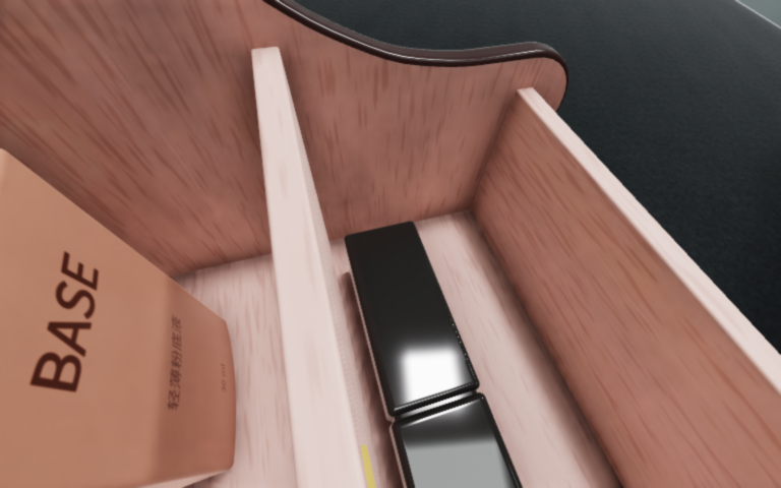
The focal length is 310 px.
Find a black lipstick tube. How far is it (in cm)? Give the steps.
Pixel: (467, 448)
Opposite edges: (395, 454), (496, 422)
Apparent span = √((496 - 395)² + (454 - 422)²) = 106 px
Real span ≈ 2.0 cm
Distance = focal length × real span / apparent span = 310 × 2.0 / 106 = 5.8 cm
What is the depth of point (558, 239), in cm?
7.1
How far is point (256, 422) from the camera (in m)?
0.07
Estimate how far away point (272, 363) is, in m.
0.08
